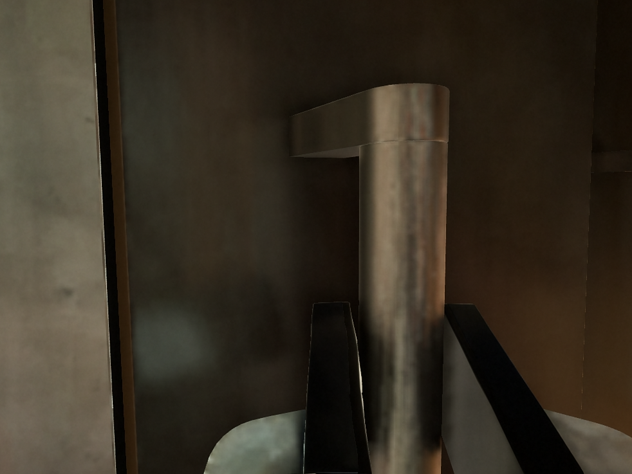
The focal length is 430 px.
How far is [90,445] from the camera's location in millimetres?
75

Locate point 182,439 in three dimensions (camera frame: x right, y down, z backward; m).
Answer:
(-0.026, 0.039, -0.084)

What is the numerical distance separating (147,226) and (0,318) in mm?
26

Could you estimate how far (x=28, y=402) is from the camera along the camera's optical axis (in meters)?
0.070

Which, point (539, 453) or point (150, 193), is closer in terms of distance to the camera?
point (539, 453)

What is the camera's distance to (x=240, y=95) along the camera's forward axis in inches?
3.33

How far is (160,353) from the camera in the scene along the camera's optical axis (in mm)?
80

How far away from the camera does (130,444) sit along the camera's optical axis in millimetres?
86

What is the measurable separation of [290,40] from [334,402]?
7.2 centimetres

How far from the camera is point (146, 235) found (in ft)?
0.255

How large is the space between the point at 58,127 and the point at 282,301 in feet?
0.171

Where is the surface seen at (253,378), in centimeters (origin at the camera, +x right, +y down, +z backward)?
(-1.3, 3.0, -9.0)

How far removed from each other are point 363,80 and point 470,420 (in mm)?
74

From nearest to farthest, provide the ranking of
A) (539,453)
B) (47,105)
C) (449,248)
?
1. (539,453)
2. (47,105)
3. (449,248)

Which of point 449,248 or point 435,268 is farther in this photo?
point 449,248

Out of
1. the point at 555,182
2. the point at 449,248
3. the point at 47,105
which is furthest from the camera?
the point at 555,182

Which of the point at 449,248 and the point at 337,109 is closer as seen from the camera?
the point at 337,109

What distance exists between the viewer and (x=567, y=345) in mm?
151

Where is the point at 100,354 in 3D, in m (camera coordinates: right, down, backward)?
(-0.037, 0.020, -0.075)

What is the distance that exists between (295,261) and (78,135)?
0.047 metres

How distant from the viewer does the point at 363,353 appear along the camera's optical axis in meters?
0.072

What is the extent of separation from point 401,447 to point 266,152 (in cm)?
6.0

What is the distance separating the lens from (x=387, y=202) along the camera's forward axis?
66mm
